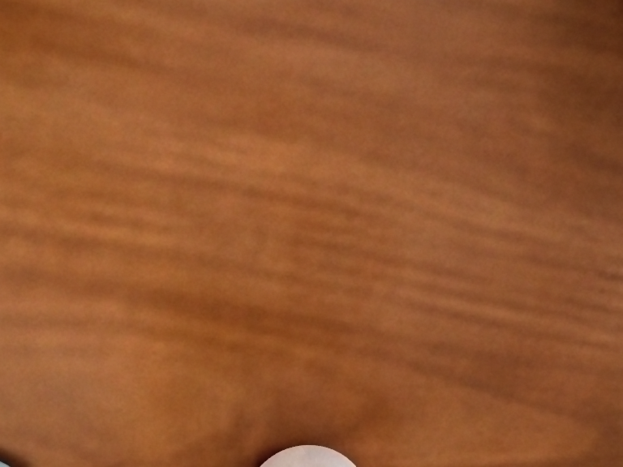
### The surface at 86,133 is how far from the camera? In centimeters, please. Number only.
14.4

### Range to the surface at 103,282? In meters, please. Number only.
0.149

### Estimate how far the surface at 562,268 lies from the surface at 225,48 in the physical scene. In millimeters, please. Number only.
115

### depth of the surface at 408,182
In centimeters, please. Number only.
16.4

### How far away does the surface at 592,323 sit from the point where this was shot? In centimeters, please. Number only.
18.2

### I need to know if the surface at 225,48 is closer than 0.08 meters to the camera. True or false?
false

